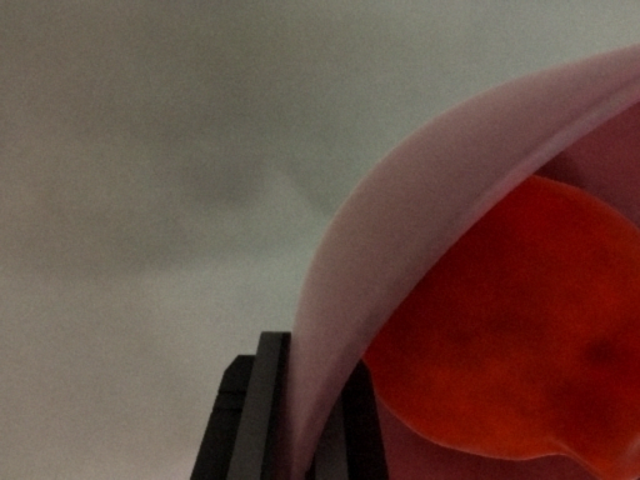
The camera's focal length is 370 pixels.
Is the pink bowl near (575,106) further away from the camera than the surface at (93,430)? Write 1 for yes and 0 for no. 0
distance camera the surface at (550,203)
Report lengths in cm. approximately 8.9 cm
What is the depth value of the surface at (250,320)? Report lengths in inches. approximately 9.1 in
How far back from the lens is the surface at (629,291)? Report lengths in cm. approximately 7.9 cm
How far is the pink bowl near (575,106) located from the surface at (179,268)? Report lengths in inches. approximately 7.7 in
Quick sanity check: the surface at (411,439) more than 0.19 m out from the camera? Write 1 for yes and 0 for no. 0
